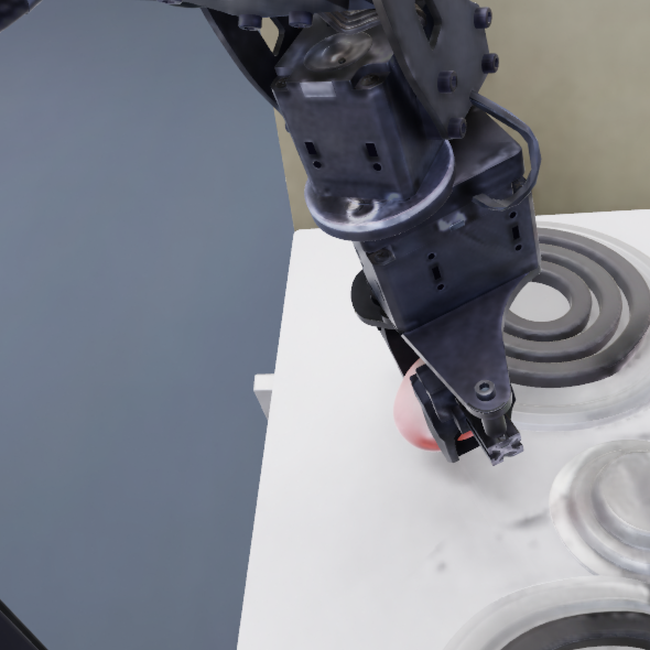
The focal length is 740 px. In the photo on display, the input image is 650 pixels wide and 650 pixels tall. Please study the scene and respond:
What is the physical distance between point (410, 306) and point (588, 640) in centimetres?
11.5

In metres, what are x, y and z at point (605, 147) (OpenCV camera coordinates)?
(0.132, -0.084, 0.357)

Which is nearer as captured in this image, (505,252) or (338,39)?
(338,39)

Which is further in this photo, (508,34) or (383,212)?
(508,34)

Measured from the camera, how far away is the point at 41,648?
36.1cm

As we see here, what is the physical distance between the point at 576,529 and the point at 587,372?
0.067 metres

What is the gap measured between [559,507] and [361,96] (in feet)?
0.559

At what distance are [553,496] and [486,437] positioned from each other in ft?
0.254

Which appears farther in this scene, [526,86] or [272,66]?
[526,86]

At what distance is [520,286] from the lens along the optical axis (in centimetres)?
21.5

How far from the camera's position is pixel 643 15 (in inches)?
12.36

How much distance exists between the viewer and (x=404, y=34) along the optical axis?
14.7 cm

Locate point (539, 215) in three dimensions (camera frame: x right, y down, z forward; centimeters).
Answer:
(11.0, -5.6, 38.6)

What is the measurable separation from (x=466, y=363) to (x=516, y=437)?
1.00 inches

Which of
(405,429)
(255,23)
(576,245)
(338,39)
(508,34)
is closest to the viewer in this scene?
(255,23)

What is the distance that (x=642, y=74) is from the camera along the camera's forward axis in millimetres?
331

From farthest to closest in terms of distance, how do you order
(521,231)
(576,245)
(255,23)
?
1. (576,245)
2. (521,231)
3. (255,23)

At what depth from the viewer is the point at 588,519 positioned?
0.830 ft

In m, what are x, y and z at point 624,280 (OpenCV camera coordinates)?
(0.131, -0.019, 0.330)

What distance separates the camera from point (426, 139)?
179 millimetres

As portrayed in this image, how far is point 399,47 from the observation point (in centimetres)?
14.7

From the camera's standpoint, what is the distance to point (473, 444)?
0.847ft
